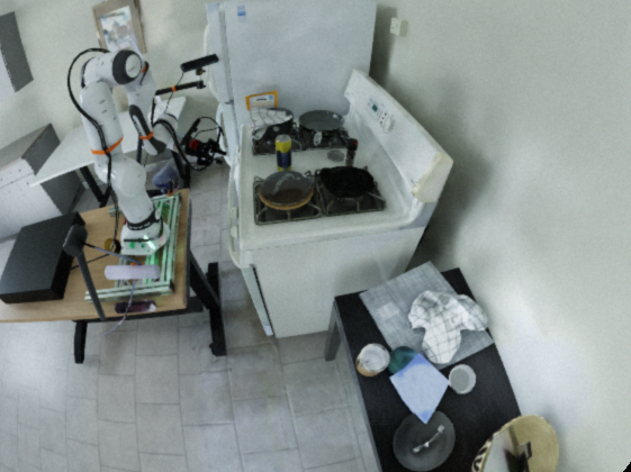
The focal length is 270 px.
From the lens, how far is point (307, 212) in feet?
2.984

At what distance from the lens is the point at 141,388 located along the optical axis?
1.210 metres

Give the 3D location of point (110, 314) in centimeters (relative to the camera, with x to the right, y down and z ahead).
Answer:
(-75.3, 29.6, 78.4)

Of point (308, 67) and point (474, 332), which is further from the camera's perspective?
point (308, 67)

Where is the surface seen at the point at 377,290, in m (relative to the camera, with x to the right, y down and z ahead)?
(0.207, 0.183, 0.886)

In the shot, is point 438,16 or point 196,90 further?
point 196,90

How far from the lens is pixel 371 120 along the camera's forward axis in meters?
0.985

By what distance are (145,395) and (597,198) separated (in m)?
2.068

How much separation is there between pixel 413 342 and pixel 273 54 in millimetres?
1269

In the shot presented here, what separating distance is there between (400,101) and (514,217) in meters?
0.801

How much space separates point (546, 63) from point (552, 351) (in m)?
0.754

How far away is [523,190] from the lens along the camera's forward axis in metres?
0.601

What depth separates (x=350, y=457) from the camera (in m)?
1.073

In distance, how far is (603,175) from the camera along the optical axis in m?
0.342

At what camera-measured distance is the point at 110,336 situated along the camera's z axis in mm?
1379

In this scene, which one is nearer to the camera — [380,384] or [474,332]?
[380,384]

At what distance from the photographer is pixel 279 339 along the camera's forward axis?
58.81 inches
